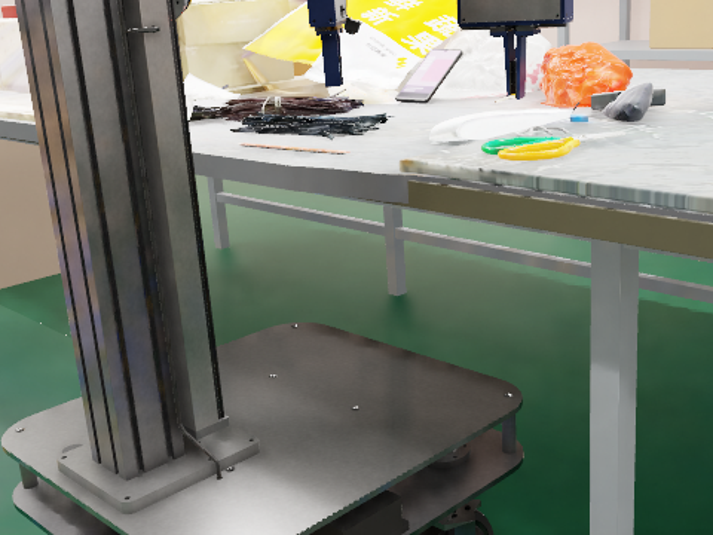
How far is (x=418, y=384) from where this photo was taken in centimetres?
130.9

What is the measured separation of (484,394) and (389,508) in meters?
0.25

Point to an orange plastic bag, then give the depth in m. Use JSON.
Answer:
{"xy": [566, 72], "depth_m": 1.612}

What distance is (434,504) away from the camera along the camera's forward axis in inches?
45.62

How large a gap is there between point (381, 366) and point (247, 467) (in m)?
0.33

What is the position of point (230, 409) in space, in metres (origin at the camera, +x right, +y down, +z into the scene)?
(-0.171, 0.194, 1.275)

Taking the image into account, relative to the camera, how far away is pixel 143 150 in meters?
1.02

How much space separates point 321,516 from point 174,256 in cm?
32.5

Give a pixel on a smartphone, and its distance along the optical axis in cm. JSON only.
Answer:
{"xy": [416, 88], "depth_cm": 178.2}

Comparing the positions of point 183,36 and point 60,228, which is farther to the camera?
point 183,36

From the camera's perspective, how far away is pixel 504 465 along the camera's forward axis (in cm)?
123.7

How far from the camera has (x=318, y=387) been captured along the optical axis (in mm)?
1324

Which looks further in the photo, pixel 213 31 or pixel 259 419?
pixel 213 31

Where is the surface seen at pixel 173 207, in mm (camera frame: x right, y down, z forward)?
(-200, -66, 1022)

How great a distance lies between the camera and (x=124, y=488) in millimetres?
1061

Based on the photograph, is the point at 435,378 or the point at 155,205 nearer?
the point at 155,205

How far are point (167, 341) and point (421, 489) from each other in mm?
383

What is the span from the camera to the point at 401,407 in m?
1.24

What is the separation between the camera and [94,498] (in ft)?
3.52
